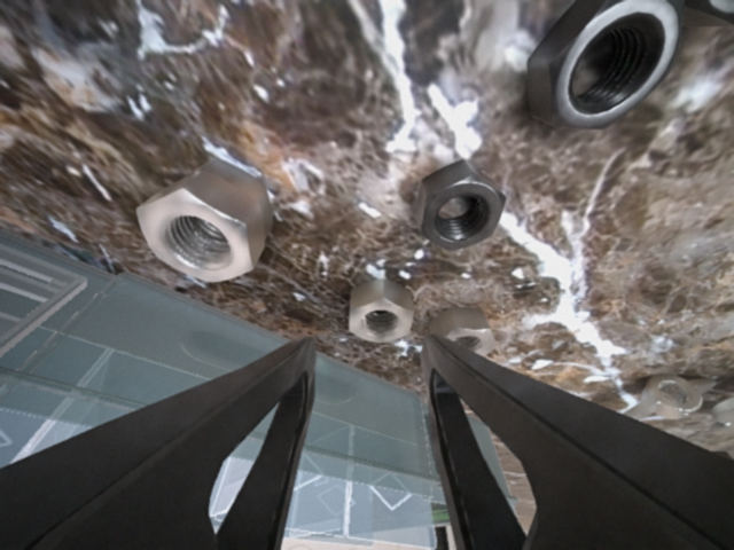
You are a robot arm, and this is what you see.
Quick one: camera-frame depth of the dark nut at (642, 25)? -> Estimated at 4.8 cm.
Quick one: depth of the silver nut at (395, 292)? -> Estimated at 10.0 cm.
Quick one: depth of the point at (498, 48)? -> Estimated at 5.8 cm.
